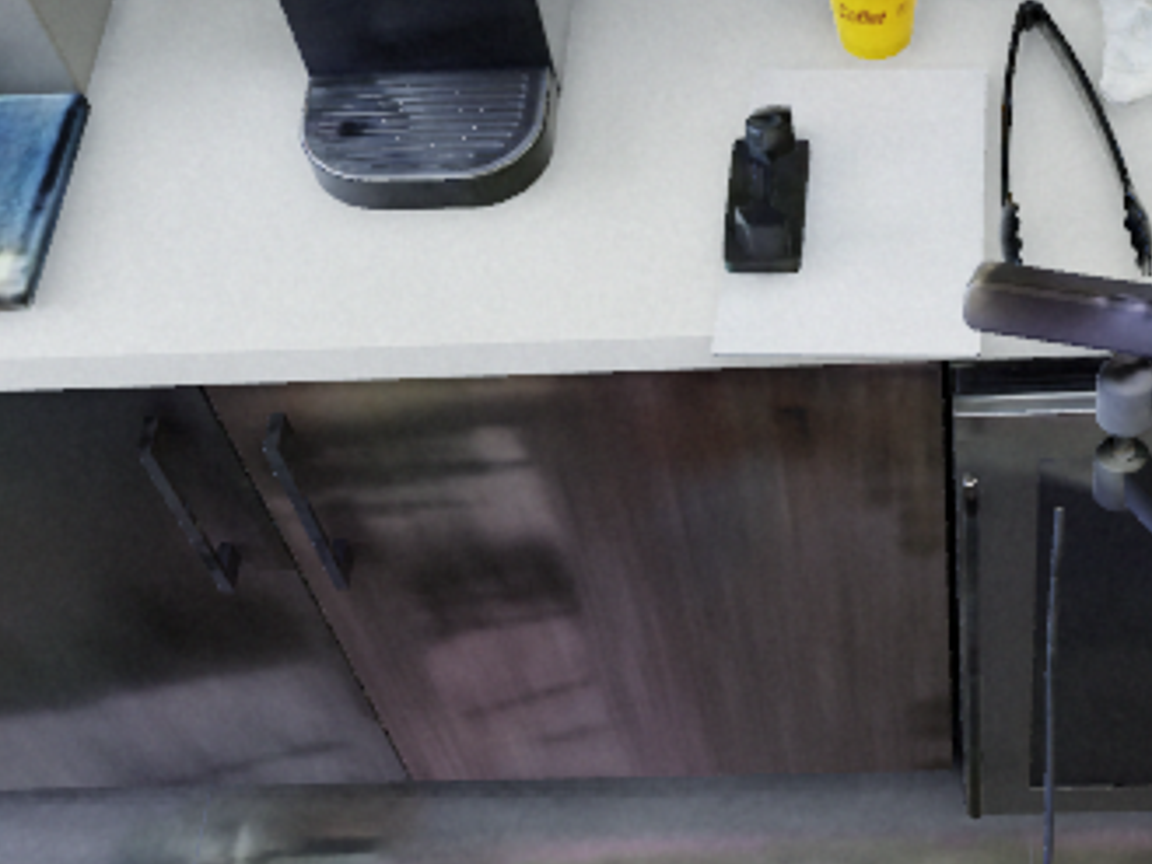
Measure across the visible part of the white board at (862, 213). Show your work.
Actual span: about 20.0 cm
Opposite edges: (724, 210), (983, 216)
Span in pixels = sqrt((983 - 724)^2 + (216 - 210)^2) = 259 px
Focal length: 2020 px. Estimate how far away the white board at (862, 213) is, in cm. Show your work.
Depth = focal length * actual span / span in pixels = 2020 * 20.0 / 259 = 156.0 cm
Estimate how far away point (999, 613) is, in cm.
178.0
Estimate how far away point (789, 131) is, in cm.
157.9
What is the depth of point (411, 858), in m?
2.238
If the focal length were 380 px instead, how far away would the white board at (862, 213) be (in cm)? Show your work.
Depth = focal length * actual span / span in pixels = 380 * 20.0 / 259 = 29.3 cm
